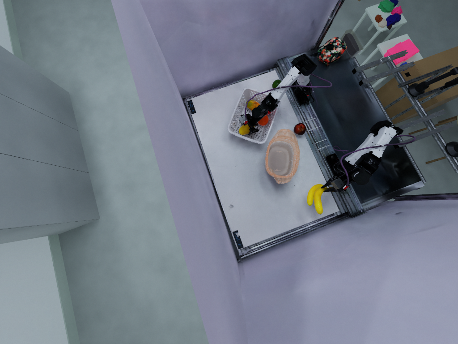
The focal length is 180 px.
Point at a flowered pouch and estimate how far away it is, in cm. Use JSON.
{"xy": [332, 51], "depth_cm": 131.1}
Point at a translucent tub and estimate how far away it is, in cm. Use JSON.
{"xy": [354, 45], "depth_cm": 133.2}
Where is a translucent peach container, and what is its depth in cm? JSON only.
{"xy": [283, 153], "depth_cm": 126.8}
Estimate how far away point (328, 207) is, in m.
1.201
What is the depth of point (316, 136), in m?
1.290
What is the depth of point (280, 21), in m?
1.082
